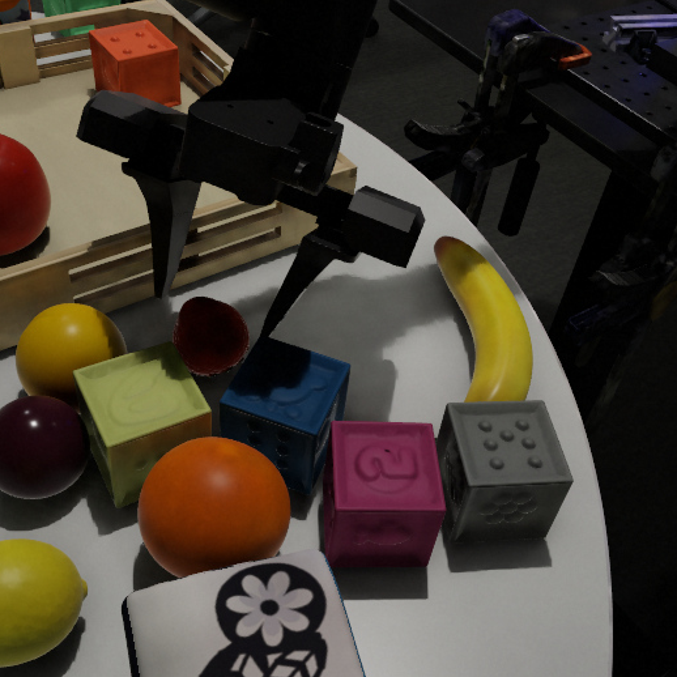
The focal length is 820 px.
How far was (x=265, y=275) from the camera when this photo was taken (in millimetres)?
575

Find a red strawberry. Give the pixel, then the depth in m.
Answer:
[226,337], 0.477 m

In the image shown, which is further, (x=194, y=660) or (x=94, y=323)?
(x=94, y=323)

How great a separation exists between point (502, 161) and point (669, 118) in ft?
0.518

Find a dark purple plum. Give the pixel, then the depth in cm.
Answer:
(22, 465), 40.2 cm

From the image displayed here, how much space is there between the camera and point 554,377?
0.531 m

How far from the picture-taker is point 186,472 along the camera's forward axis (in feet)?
1.219

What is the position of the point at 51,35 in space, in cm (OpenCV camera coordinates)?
(-27.1, -28.6, 78.6)

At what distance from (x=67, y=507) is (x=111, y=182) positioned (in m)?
0.285

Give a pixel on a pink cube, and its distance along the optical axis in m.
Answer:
(390, 509), 0.384 m

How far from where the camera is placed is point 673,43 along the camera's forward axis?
75.5cm

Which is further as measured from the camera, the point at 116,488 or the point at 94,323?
the point at 94,323

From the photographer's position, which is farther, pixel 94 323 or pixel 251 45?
pixel 94 323

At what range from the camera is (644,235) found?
2.193 feet

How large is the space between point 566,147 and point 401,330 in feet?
5.770

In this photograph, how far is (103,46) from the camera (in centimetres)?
66.4

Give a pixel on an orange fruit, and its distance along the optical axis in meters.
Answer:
(226, 498), 0.365 meters

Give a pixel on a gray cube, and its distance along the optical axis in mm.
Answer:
[510,445], 422 mm

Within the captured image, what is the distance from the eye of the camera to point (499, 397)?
0.470 metres

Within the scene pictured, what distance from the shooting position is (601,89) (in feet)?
2.390

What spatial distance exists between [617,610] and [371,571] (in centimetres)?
81.5

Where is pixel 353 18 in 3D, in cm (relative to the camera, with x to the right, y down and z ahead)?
(0.8, -15.9, 40.9)
